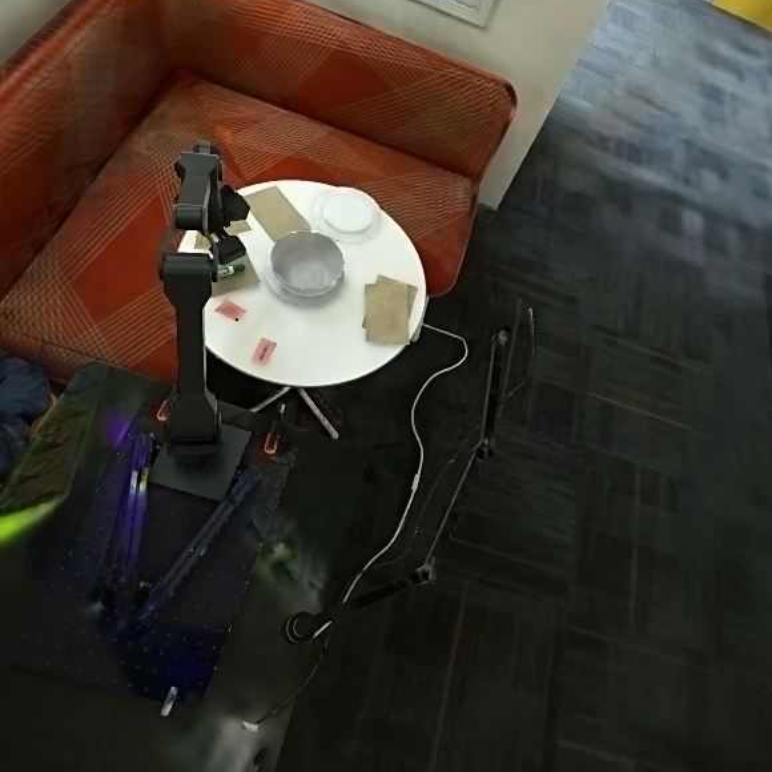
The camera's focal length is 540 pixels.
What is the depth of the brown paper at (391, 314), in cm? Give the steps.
Physical size: about 10.6 cm
Edge pixels: (366, 314), (408, 314)
Size in the image = 408 - 366 = 42 px
Distance = focal length * physical size / size in the image = 540 * 10.6 / 42 = 136.3 cm
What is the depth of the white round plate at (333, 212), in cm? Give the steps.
Physical size: about 18.5 cm
Edge pixels: (313, 215), (382, 215)
Size in the image = 382 - 313 = 69 px
Distance = focal length * physical size / size in the image = 540 * 18.5 / 69 = 144.8 cm
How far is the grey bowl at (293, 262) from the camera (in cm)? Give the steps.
Physical size: about 17.3 cm
Edge pixels: (273, 246), (339, 279)
Size in the image = sqrt((339 - 273)^2 + (279 - 246)^2) = 74 px
Distance = focal length * physical size / size in the image = 540 * 17.3 / 74 = 126.2 cm
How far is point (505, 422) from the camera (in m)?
2.101
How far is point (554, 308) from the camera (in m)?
2.429
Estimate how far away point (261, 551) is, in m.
1.000
